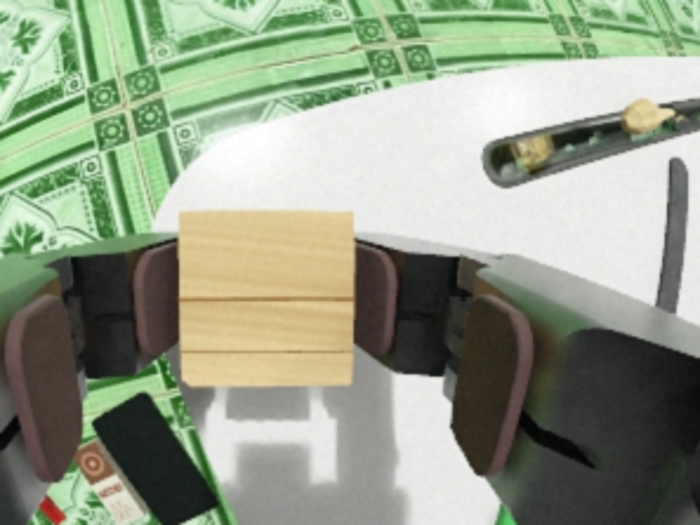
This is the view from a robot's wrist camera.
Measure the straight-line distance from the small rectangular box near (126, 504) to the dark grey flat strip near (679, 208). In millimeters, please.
778 mm
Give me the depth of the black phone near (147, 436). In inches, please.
20.9 in
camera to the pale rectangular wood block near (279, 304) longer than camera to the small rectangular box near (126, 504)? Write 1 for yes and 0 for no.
0
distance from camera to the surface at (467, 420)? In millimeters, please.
75 mm
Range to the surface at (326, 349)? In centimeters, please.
11.5 cm
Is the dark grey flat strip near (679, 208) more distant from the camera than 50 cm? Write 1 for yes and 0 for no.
0
